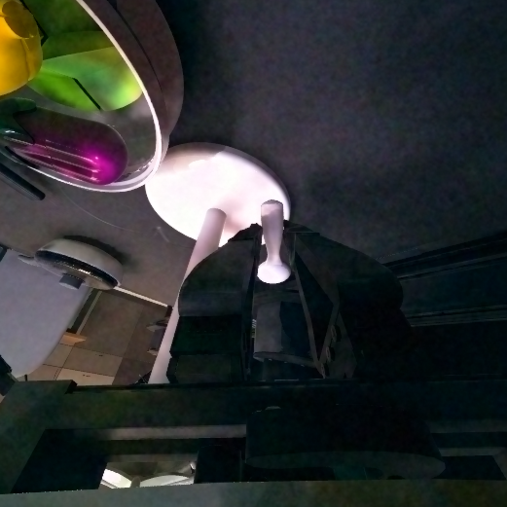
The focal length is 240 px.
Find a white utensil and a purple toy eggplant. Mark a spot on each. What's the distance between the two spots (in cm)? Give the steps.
White utensil: at (274, 219), depth ≈ 13.7 cm
Purple toy eggplant: at (72, 142), depth ≈ 12.3 cm
Offset in the image plane ≈ 11.2 cm
Depth offset = 13.7 − 12.3 = 1.4 cm
Distance = √(offset in the image plane² + depth offset²) = √(11.2² + 1.4²) = 11.3 cm
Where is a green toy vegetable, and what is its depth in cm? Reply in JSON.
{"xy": [82, 100], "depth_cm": 13.2}
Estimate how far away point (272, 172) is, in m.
0.193
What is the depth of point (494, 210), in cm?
19.5
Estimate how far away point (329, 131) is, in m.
0.160
